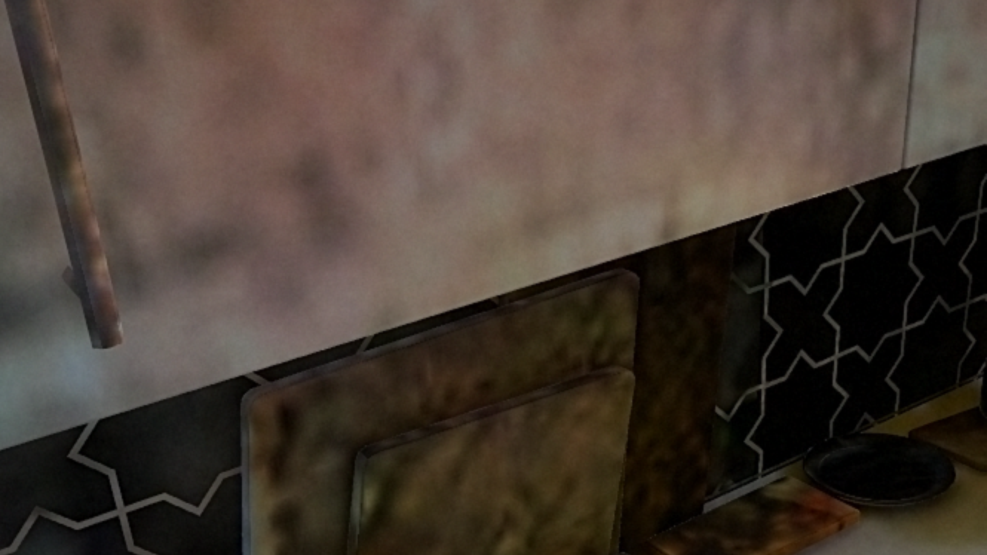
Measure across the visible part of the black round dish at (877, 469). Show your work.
Actual size: about 14.5 cm
Edge pixels: (802, 469), (953, 469)
Size in the image = 953 - 802 = 151 px
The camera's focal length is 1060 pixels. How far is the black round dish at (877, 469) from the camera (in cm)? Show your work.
Distance from the camera = focal length * actual size / size in the image = 1060 * 14.5 / 151 = 101.8 cm
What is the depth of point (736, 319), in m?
1.02
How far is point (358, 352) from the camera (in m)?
0.81
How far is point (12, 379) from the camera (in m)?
0.36
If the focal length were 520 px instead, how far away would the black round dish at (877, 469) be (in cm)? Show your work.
Distance from the camera = focal length * actual size / size in the image = 520 * 14.5 / 151 = 49.9 cm
